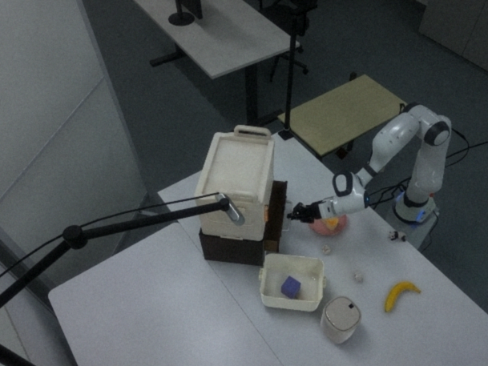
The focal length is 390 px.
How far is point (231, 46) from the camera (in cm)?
285.2
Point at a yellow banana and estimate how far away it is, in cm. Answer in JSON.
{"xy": [408, 284], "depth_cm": 166.9}
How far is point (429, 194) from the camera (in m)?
1.91
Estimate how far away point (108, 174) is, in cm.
224.1
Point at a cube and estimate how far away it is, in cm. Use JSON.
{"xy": [290, 291], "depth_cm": 158.8}
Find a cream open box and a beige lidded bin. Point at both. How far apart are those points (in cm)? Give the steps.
Cream open box: at (276, 275), depth ≈ 169.4 cm
Beige lidded bin: at (336, 311), depth ≈ 146.5 cm
Difference in the image plane ≈ 24.4 cm
Depth difference = 169.4 - 146.5 = 22.9 cm
Total distance = √(difference in the image plane² + depth difference²) = √(24.4² + 22.9²) = 33.5 cm
